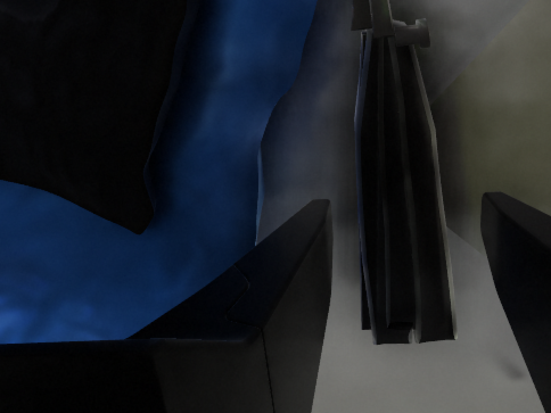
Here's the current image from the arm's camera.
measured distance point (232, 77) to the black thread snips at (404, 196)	1.8 inches
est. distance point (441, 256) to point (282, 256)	1.9 inches
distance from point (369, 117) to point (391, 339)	2.3 inches
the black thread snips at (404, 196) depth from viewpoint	4.2 inches
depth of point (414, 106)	3.8 inches
